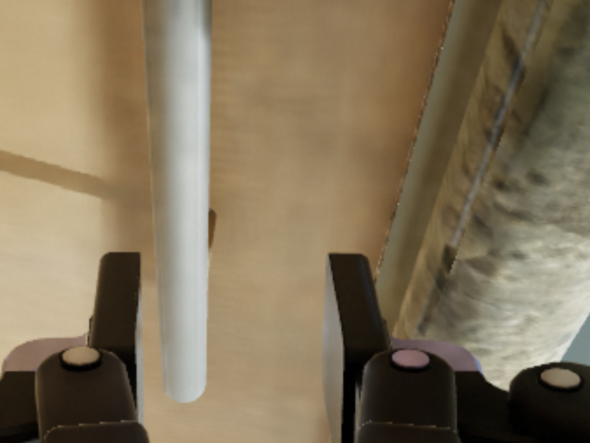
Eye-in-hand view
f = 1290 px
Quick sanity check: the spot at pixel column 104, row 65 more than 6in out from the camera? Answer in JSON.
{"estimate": true}

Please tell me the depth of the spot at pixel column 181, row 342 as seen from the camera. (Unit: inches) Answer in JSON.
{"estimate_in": 11.0}

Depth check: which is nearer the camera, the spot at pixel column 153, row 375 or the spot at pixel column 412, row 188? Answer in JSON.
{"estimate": "spot at pixel column 412, row 188"}

